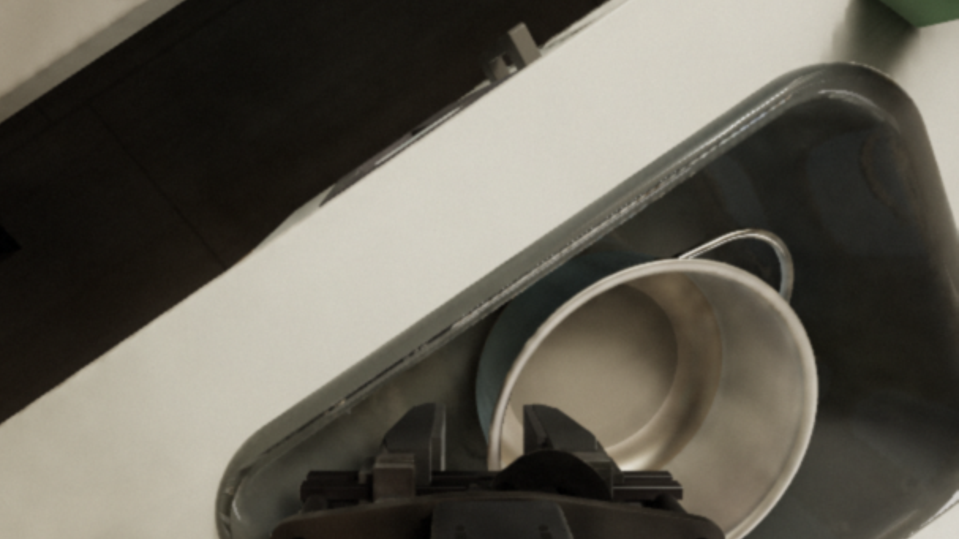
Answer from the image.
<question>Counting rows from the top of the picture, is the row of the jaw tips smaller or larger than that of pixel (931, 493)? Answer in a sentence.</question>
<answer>The row number is smaller for the jaw tips.</answer>
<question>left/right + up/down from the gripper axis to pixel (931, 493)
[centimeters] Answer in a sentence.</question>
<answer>Move the gripper 16.8 centimetres right and 2.7 centimetres down.</answer>
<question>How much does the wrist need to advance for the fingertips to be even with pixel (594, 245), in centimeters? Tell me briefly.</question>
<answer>Roughly 3.8 centimetres.</answer>
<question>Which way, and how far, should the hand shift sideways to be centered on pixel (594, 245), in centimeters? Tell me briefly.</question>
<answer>Best guess: 4.8 centimetres right.</answer>
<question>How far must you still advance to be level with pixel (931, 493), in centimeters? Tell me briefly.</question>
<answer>1.2 centimetres along the approach axis.</answer>
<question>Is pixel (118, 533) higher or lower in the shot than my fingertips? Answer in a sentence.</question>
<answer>Pixel (118, 533) is lower in the shot.</answer>
